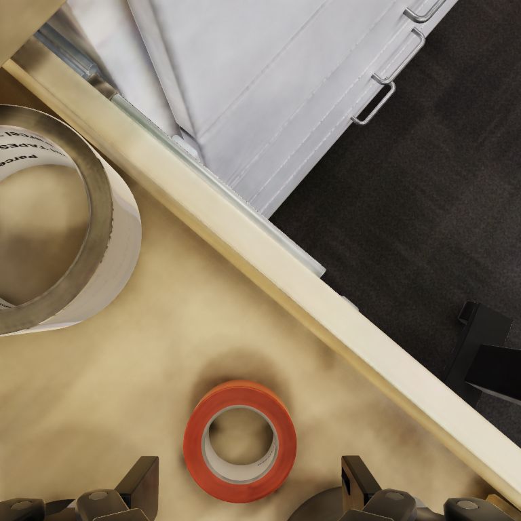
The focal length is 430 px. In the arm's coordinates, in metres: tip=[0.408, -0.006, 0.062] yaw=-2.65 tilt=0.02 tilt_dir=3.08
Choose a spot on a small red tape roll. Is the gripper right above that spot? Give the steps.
Small red tape roll: at (271, 408)
Where the gripper would land: (249, 441)
Error right in the picture ≈ 0.010 m
Error up in the picture ≈ 0.021 m
Picture right, in the arm's axes = (cos(yaw), sin(yaw)) = (cos(-2.65), sin(-2.65)) = (-0.882, -0.472)
Picture up, in the arm's axes = (-sin(yaw), cos(yaw)) = (0.472, -0.882)
Move = error right * picture right + error up * picture up = 0.010 * (-0.882, -0.472) + 0.021 * (0.472, -0.882) = (0.001, -0.023) m
New position = tip + move = (0.408, -0.006) + (0.001, -0.023) = (0.409, -0.029) m
Distance to move = sqrt(0.001^2 + (-0.023)^2) = 0.023 m
Lined up (within 0.02 m)? 0.023 >= 0.02, so no
